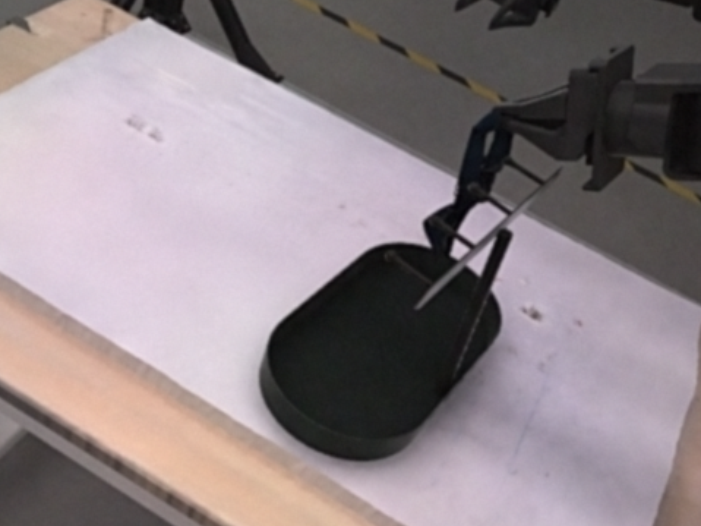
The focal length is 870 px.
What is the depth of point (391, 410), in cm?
77.7
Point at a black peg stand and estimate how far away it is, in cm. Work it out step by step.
Location: (401, 353)
Edge pixels: (378, 244), (477, 364)
Size in the image = √((477 - 378)² + (364 - 244)²) = 156 px
True size ≈ 15.8 cm
Depth = focal length · true size / size in the image = 870 · 15.8 / 156 = 88.1 cm
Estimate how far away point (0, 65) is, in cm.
103.6
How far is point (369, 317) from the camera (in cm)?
85.3
